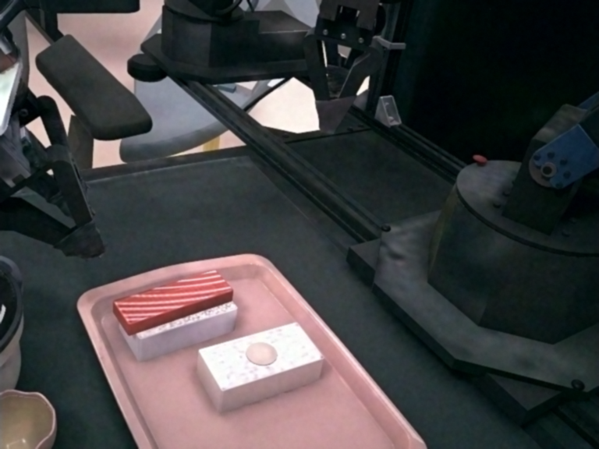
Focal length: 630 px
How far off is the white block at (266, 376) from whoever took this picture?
0.381 meters
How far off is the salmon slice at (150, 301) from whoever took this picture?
0.407 meters
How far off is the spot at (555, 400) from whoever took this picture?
0.408 meters
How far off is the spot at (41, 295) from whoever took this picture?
0.445 meters
